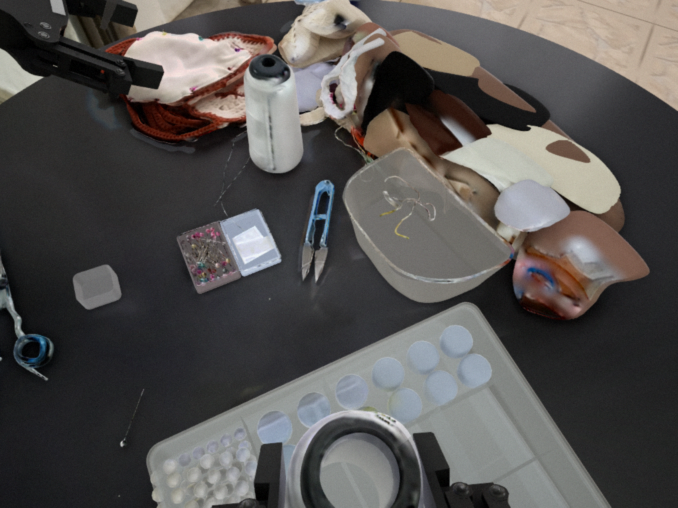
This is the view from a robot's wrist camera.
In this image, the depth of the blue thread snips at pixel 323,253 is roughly 17.2 inches.
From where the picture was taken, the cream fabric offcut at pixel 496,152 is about 16.5 inches away.
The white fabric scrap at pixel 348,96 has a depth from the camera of 17.8 inches.
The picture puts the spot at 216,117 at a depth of 19.5 inches.
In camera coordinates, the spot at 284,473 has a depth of 6.8 inches.
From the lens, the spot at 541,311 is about 16.3 inches away.
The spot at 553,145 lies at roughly 18.5 inches from the camera.
